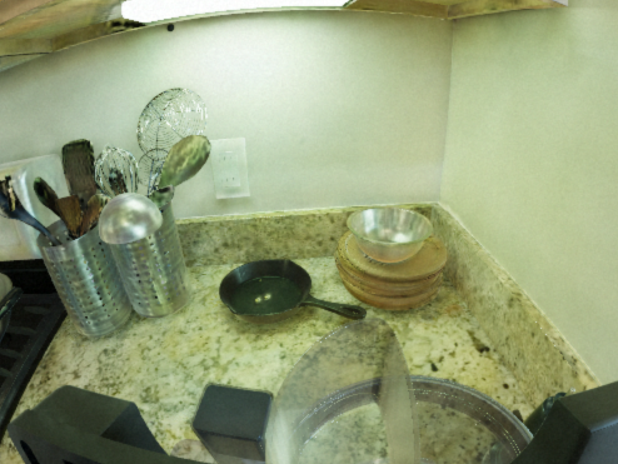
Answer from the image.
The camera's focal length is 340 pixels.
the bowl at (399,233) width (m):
0.122
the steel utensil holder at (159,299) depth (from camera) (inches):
19.7
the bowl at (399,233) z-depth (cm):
59.2
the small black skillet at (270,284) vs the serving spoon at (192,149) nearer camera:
serving spoon
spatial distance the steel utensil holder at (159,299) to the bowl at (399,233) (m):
0.427
